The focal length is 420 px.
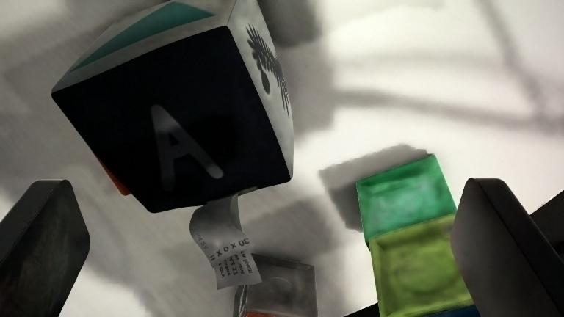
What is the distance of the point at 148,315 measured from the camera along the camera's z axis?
37.4cm

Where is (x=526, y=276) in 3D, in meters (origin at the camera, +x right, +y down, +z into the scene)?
(0.040, 0.019, 0.068)

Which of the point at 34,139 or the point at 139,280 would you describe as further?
the point at 139,280

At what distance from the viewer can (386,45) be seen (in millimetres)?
229

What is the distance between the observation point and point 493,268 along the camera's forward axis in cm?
7.8

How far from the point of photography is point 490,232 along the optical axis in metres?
0.079

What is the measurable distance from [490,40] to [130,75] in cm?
18.7

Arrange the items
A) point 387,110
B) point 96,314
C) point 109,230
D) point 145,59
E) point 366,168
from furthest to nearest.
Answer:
1. point 96,314
2. point 109,230
3. point 366,168
4. point 387,110
5. point 145,59

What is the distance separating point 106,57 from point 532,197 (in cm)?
28.4

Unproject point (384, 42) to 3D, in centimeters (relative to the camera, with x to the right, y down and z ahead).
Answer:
(5.6, -6.4, 22.8)

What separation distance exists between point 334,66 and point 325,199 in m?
0.100

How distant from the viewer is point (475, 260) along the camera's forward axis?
85 millimetres

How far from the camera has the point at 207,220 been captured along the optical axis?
7.03 inches

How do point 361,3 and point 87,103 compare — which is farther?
point 361,3

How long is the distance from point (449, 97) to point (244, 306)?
0.201m

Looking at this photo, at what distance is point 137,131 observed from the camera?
16.7cm

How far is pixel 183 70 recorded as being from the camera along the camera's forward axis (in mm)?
154

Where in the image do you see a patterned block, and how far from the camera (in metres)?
(154, 90), 0.158 metres
